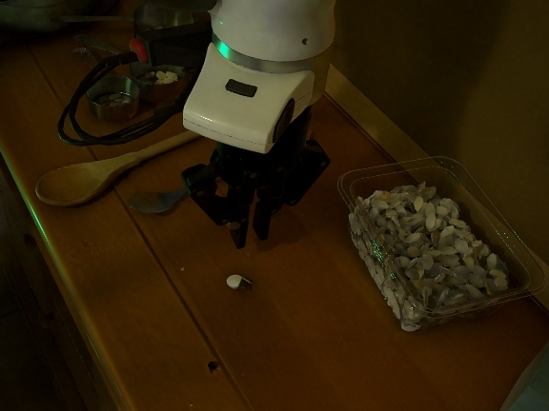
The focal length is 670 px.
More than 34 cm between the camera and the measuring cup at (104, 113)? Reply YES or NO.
YES
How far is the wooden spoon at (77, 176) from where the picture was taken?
69.8 cm
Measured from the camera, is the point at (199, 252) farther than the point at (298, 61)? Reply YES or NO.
YES
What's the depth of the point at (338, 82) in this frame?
83.0 cm
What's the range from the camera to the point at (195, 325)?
59.8 cm
